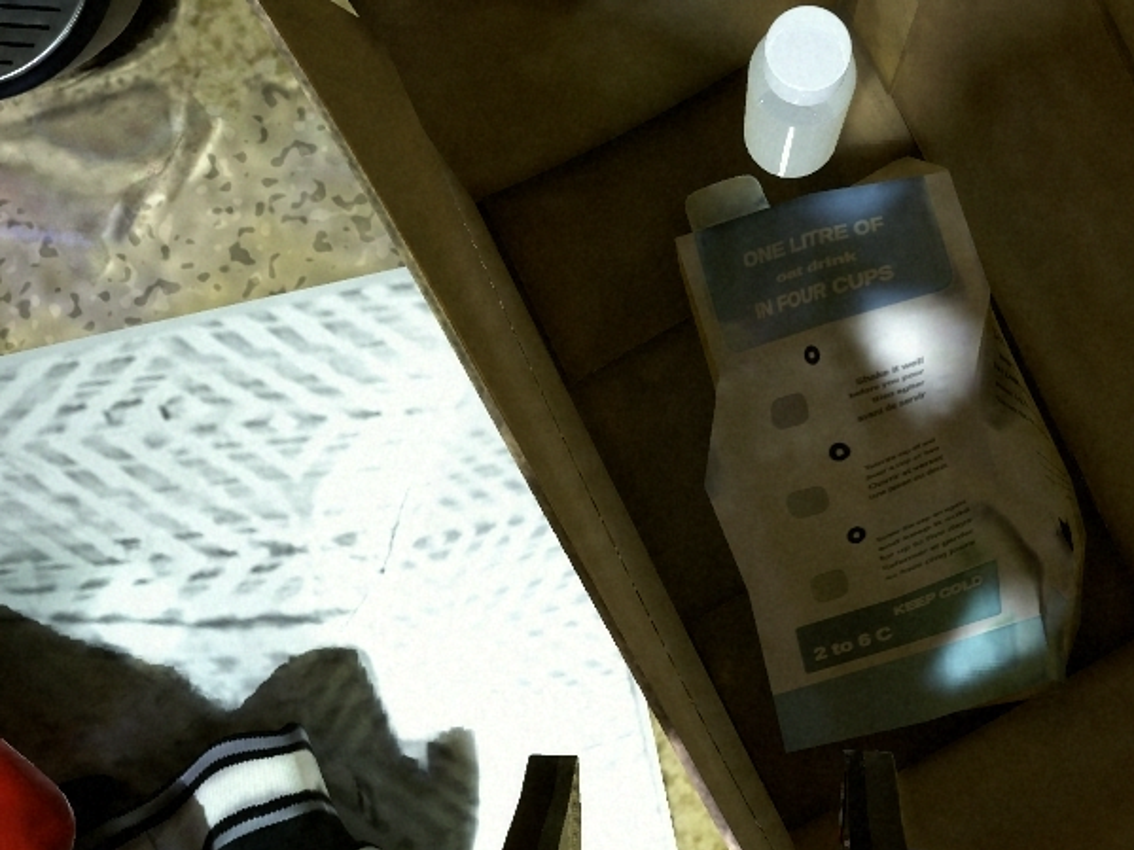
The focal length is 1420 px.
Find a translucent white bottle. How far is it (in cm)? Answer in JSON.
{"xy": [769, 123], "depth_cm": 44.8}
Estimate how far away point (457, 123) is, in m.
0.425
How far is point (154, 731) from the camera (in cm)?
50.4
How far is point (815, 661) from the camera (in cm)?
45.2
